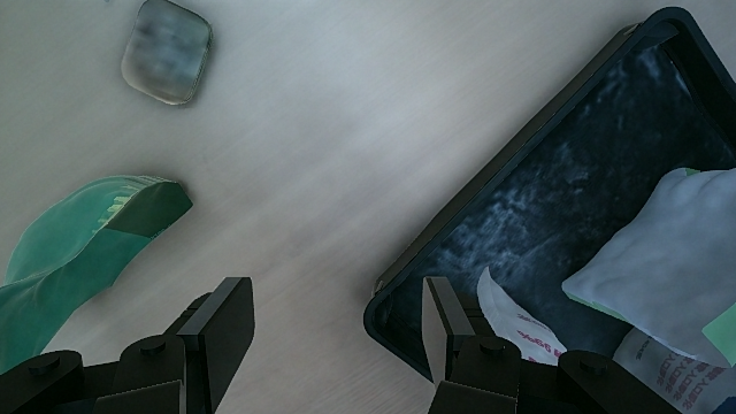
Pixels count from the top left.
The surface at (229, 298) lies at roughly 11.3 cm from the camera.
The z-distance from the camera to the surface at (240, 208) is 27.4 cm.
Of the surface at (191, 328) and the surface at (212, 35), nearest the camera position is the surface at (191, 328).
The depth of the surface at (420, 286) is 30.0 cm.
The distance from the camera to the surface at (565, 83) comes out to 28.0 cm.
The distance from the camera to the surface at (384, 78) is 26.4 cm.
